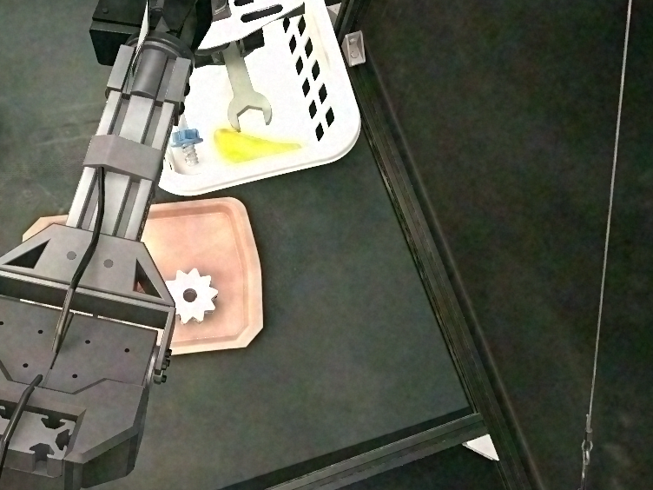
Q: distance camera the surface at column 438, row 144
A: I'd say 72.0 centimetres.
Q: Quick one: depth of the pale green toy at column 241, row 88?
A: Close to 74.9 centimetres.
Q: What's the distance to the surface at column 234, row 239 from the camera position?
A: Its depth is about 78.8 centimetres.
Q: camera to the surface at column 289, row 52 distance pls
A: It's about 82.2 centimetres away.
